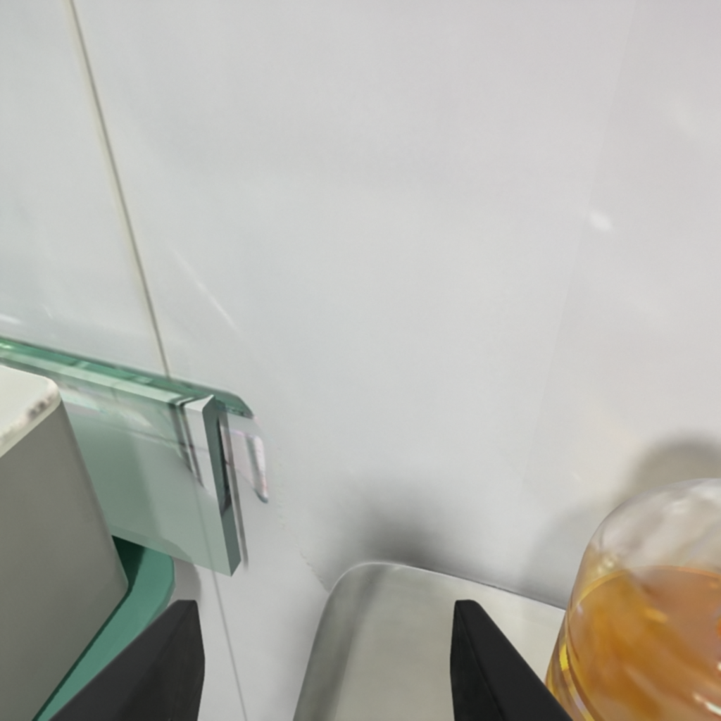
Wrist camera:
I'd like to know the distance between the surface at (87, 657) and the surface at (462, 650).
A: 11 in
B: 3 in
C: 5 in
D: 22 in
A
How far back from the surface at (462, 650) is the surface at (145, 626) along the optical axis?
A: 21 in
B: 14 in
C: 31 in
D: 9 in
D
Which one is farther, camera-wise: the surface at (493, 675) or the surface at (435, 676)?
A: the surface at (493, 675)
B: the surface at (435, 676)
B
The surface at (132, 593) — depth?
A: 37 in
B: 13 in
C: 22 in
B
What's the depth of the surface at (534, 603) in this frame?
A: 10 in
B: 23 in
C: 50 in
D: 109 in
A
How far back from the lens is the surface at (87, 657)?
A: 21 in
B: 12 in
B
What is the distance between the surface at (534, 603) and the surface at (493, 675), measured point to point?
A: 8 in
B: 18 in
A
